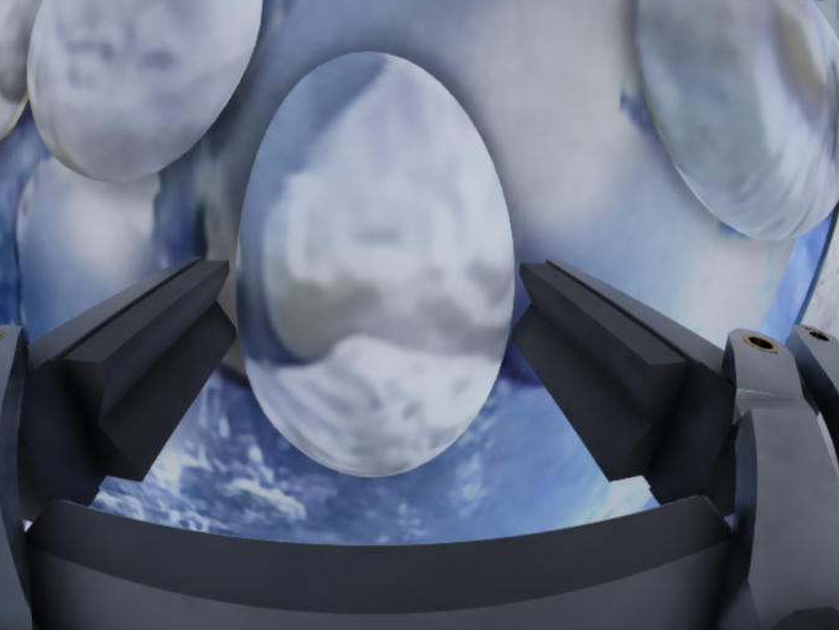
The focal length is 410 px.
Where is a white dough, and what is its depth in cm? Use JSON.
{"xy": [363, 200], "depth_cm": 8.9}
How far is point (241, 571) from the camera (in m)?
0.02
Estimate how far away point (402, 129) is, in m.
0.09
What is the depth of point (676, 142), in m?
0.09
